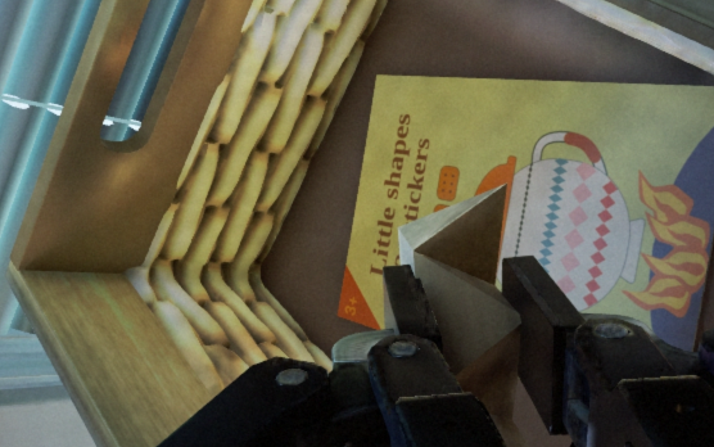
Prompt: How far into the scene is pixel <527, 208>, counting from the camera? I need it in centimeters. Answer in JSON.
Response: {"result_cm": 27.5}

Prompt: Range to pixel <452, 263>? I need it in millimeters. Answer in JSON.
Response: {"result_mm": 172}

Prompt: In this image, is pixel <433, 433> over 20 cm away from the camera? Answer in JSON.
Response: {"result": false}

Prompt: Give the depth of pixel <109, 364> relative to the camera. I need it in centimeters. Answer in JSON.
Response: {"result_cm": 26.9}

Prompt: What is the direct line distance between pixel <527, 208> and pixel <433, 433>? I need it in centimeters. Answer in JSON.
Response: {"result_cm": 18.8}

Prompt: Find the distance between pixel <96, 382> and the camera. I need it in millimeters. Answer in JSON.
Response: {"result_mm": 258}

